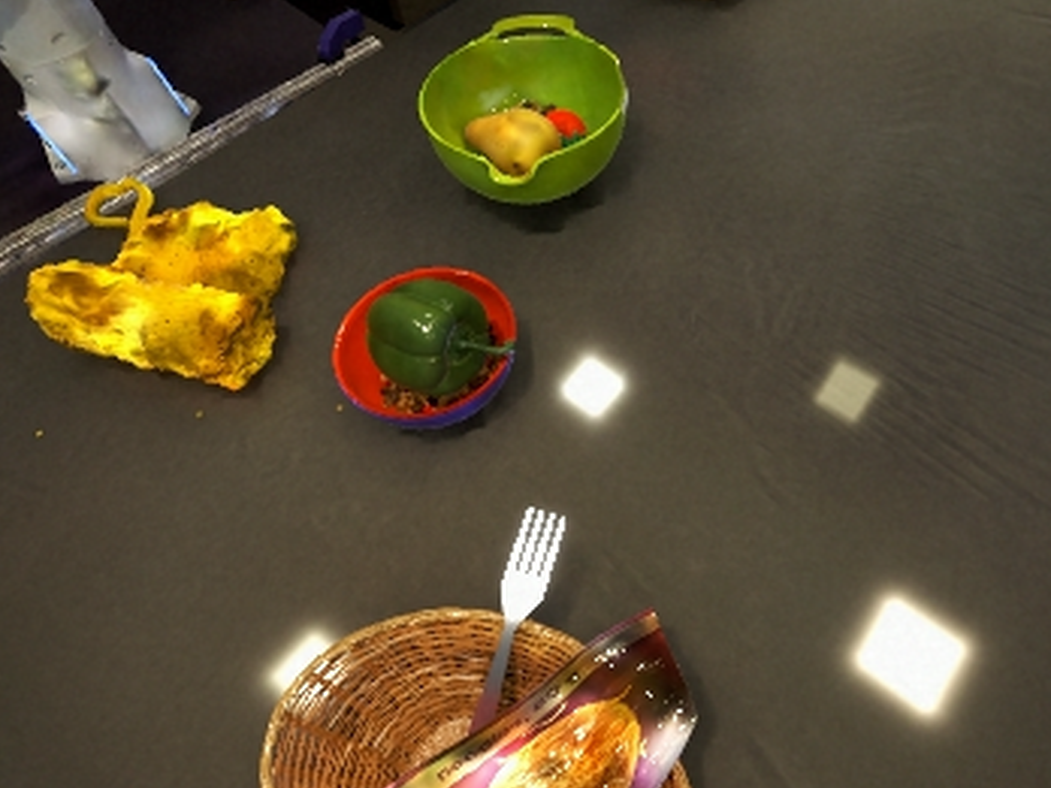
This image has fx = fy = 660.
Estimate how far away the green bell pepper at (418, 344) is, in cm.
46.5
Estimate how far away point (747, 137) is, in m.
0.674
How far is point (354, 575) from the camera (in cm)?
45.1
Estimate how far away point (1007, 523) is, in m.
0.446
